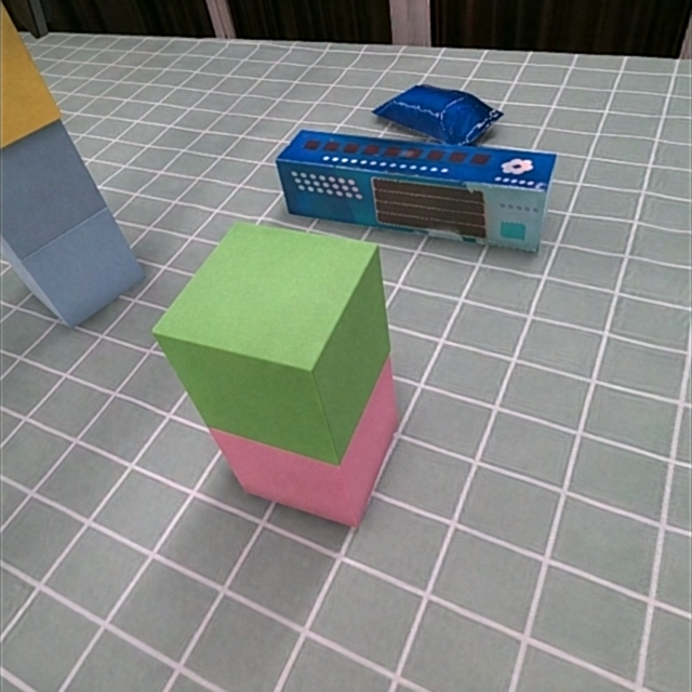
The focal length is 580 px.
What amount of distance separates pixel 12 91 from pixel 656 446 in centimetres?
41.9

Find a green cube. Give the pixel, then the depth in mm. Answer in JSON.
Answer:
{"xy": [271, 296], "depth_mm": 229}

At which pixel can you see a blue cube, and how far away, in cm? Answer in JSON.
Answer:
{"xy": [51, 194], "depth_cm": 38.4}

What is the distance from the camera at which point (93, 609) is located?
0.299 meters

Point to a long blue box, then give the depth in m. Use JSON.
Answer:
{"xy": [434, 188], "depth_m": 0.418}

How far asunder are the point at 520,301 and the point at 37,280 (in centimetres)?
33.7

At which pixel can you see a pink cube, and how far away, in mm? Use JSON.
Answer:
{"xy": [344, 487], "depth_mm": 272}

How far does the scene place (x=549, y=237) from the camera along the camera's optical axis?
1.432 ft

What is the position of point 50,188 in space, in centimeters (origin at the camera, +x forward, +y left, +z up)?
(38.2, 19.6, 10.4)

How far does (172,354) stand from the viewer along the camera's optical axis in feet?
0.765

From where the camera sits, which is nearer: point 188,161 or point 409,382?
point 409,382

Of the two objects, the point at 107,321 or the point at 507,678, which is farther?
the point at 107,321

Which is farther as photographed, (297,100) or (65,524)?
(297,100)

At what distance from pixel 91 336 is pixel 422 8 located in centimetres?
65.5

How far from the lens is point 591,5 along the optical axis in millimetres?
884

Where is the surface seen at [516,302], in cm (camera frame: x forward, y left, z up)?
(39.7, -11.7, 3.0)

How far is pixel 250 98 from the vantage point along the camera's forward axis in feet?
2.128

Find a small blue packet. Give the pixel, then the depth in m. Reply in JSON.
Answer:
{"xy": [444, 115], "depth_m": 0.518}

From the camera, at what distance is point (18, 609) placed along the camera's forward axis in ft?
1.000

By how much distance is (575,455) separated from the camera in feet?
1.048

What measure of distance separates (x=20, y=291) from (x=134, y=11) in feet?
2.625

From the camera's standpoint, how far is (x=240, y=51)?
73.6 cm
